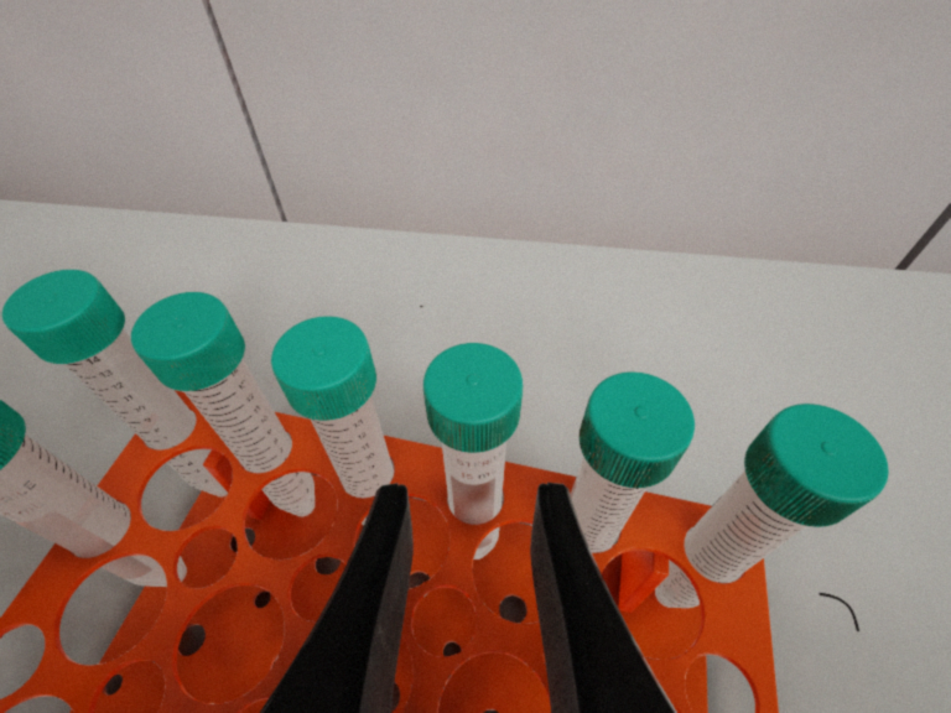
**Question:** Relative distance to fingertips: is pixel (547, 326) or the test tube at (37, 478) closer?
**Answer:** test tube at (37, 478)

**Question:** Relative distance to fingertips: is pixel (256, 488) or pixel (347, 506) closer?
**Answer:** pixel (347, 506)

